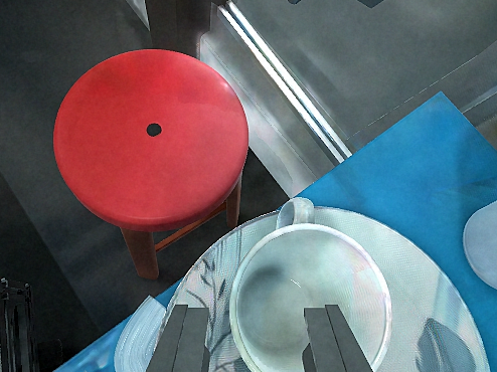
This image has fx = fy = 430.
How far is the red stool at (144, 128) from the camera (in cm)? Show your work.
True span ~ 28.8 cm
Opposite edges: (101, 62), (205, 222)
Apparent span = sqrt((205 - 101)**2 + (222 - 62)**2) = 191 px
Distance = focal length * true span / apparent span = 430 * 28.8 / 191 = 64.8 cm
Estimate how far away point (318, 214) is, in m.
0.323
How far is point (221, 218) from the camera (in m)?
1.034
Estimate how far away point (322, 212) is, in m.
0.324
